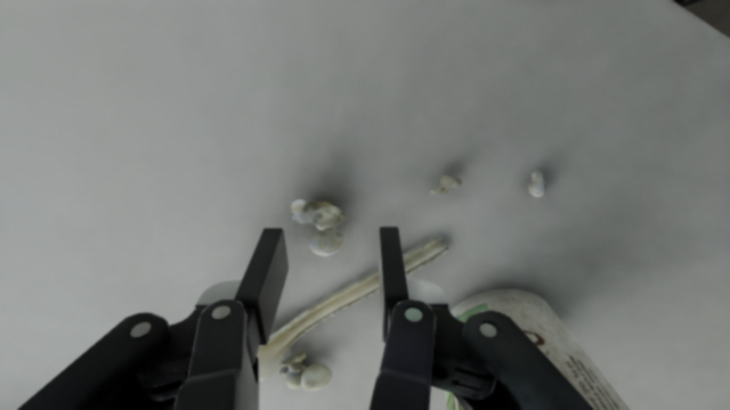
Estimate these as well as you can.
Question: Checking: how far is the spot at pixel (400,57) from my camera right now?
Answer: The camera is 11.7 centimeters from the spot at pixel (400,57).

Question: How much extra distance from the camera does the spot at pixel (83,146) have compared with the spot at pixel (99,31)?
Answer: Depth difference is 2.0 centimeters.

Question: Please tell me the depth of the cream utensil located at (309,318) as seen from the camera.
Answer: That's 17.8 centimeters.

